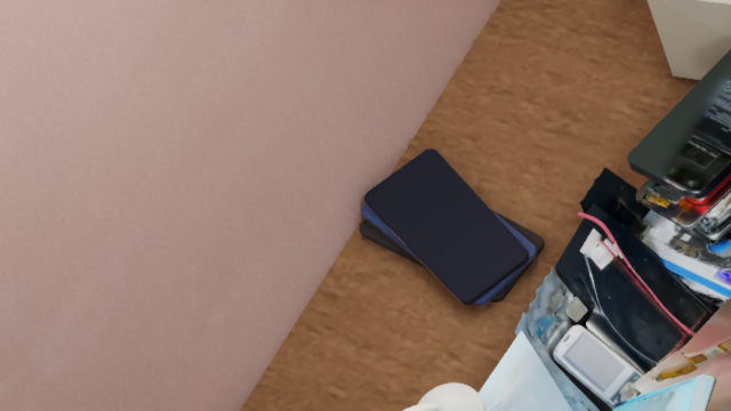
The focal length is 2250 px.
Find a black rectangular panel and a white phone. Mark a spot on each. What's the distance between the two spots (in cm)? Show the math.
Black rectangular panel: pixel (597, 267), depth ~ 186.7 cm
White phone: pixel (585, 364), depth ~ 184.7 cm
Gap in the image plane ~ 8.0 cm
Depth gap = 186.7 - 184.7 = 2.0 cm
Straight-line distance = sqrt(gap in the image plane**2 + depth gap**2) = sqrt(8.0**2 + 2.0**2) = 8.2 cm
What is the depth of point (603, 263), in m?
1.869
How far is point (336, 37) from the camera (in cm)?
197.3
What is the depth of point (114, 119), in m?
1.752
